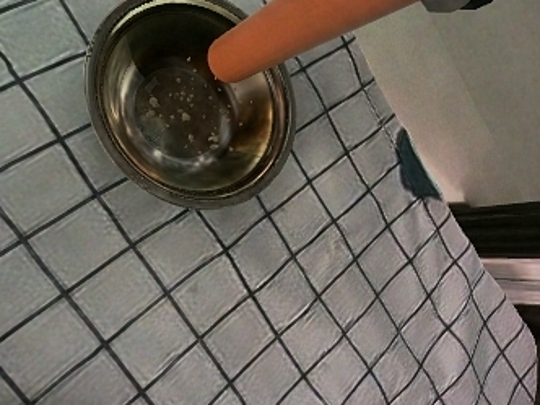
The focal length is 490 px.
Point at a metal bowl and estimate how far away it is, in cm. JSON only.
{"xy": [251, 135], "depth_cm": 33.1}
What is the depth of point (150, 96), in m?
0.311
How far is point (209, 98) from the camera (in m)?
0.333
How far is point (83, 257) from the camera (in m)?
0.288
